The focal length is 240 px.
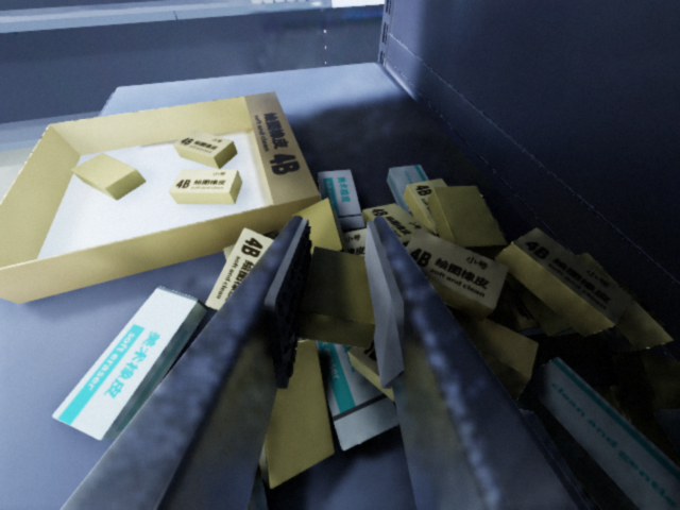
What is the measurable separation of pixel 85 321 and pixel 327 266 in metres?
0.122

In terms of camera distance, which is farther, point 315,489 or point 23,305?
point 23,305

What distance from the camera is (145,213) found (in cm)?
14.8

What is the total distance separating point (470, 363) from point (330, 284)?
0.159 feet

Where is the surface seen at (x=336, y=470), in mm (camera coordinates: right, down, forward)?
(-1, 75, 84)

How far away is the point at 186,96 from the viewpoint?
0.241 meters

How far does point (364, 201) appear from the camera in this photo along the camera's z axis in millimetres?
158

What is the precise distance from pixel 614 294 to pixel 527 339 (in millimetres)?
33

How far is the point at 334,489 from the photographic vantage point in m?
0.081

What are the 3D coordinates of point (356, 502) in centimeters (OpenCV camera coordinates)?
(0.5, 8.2, 7.9)

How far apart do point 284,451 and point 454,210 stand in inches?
4.40

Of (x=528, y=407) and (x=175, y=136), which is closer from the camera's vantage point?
(x=528, y=407)

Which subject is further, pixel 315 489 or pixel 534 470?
pixel 315 489

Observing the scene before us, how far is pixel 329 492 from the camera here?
80mm

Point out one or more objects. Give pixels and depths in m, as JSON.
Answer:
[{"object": "yellow eraser", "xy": [335, 302], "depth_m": 0.068}]

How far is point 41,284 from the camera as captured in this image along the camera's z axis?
0.365 feet

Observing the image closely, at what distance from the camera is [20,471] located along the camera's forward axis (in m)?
0.083

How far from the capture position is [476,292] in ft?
0.277
